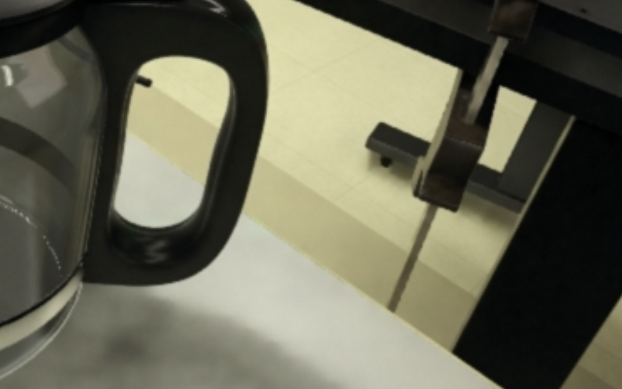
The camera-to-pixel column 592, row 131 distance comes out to fifty-one centimetres.
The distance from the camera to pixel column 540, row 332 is fifty-nine centimetres.
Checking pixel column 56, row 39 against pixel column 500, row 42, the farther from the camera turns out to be pixel column 500, row 42.
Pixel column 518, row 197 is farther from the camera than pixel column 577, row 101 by one hundred twenty-eight centimetres.
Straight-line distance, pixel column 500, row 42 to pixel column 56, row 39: twenty-three centimetres.
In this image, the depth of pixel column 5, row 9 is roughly twenty-four centimetres.
